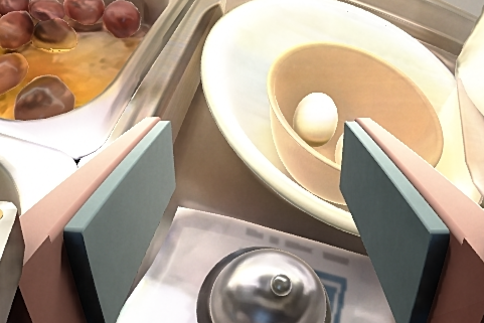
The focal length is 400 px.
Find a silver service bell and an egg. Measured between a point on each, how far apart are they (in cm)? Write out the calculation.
Silver service bell: pixel (238, 321), depth ≈ 20.9 cm
Egg: pixel (315, 118), depth ≈ 31.9 cm
Offset across the image ≈ 14.3 cm
Depth offset = 31.9 - 20.9 = 11.0 cm
Total distance = √(offset across the image² + depth offset²) = √(14.3² + 11.0²) = 18.0 cm
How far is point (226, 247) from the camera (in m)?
0.260
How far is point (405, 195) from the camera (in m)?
0.059
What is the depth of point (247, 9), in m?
0.321
